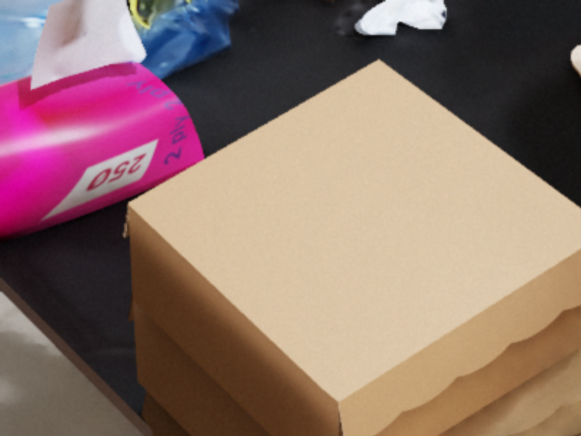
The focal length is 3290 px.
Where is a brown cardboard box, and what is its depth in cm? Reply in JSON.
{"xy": [384, 244], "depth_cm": 193.7}
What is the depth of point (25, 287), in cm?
225.9
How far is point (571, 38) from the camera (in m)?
2.48
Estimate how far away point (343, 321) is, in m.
1.89
